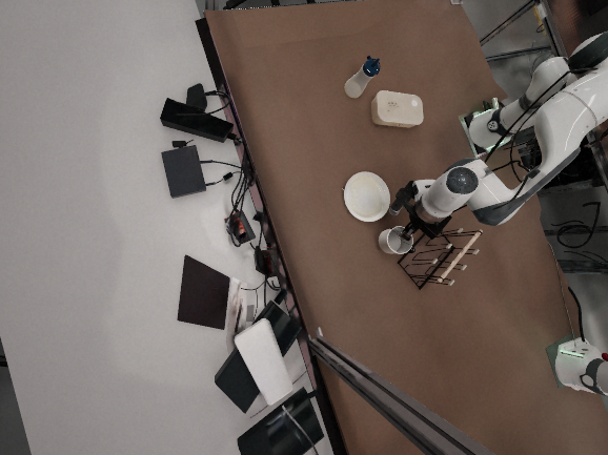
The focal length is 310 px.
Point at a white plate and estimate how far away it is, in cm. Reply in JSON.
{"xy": [361, 199], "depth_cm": 114.3}
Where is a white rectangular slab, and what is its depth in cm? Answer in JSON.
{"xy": [278, 386], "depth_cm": 90.9}
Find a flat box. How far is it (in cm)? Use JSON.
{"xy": [191, 178], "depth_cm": 97.6}
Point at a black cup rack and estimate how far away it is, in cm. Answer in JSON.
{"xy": [425, 266], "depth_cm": 117.9}
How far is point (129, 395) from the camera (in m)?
0.872
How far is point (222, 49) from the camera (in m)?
1.080
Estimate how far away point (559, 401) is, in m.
1.260
